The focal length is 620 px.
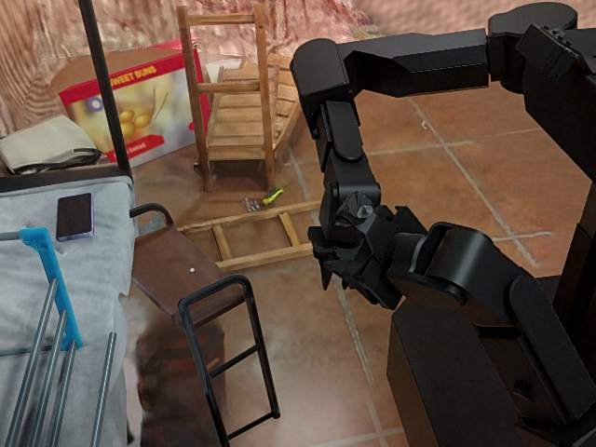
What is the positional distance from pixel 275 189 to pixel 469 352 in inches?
43.46

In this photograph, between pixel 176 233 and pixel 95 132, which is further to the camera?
pixel 95 132

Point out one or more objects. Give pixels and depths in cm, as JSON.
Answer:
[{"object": "black phone", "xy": [78, 212], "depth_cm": 136.3}, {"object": "slatted wooden furniture", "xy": [263, 115], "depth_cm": 204.2}, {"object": "rack", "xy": [104, 388], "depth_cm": 98.2}, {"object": "brown seat", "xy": [151, 272], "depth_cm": 137.5}]

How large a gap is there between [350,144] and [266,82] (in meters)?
1.104

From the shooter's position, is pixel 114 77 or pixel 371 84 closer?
pixel 371 84

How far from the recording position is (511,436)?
45.16 inches

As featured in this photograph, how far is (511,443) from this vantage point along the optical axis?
1135 millimetres

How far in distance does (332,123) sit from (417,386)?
0.587 metres

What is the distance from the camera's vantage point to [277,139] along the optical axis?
7.548ft

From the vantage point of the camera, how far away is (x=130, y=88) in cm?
225.2

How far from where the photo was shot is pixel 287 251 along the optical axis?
6.304 feet

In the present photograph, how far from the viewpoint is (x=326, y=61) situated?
105.2 cm

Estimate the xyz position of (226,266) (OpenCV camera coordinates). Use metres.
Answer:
(-0.215, 0.131, 1.878)

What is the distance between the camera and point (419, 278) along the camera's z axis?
0.616 metres

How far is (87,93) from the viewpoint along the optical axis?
2.153 meters

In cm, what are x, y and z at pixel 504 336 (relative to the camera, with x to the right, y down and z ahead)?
(20.6, 11.3, 62.2)

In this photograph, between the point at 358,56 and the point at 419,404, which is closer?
the point at 358,56

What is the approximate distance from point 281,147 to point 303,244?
0.475m
